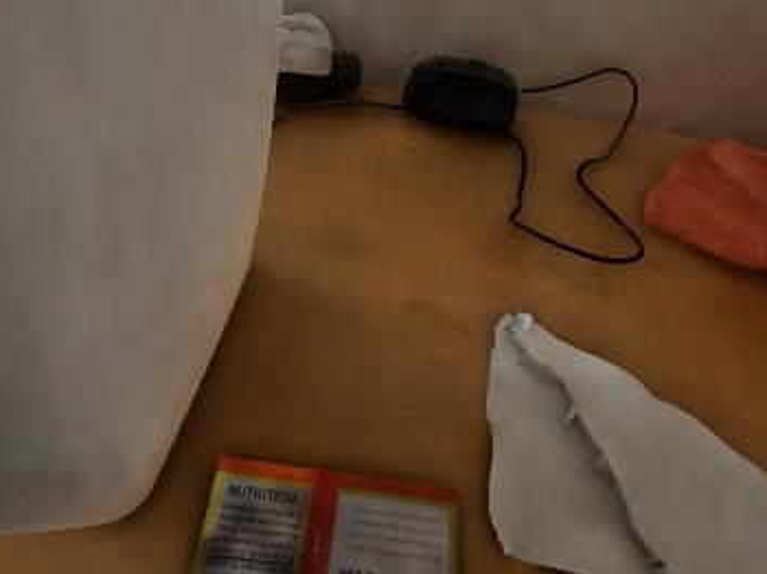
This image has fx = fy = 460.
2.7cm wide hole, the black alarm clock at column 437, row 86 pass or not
No
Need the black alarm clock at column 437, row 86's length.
Approximately 10.3cm.
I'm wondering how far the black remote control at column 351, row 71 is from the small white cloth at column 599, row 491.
Around 39.7cm, point to point.
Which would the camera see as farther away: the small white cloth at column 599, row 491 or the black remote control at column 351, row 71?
The more distant is the black remote control.
